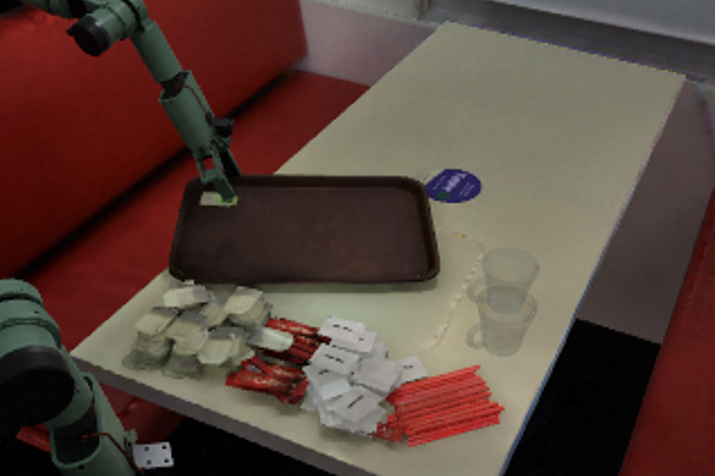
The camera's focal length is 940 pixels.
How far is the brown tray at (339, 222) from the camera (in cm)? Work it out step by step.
Actual size: about 41.9 cm
Edge pixels: (176, 228), (434, 228)
Apparent size = 434 - 176 = 258 px
Depth = focal length * actual size / apparent size = 940 * 41.9 / 258 = 152.7 cm
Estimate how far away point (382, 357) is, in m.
1.305
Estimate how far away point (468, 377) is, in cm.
128.8
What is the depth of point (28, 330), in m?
0.667
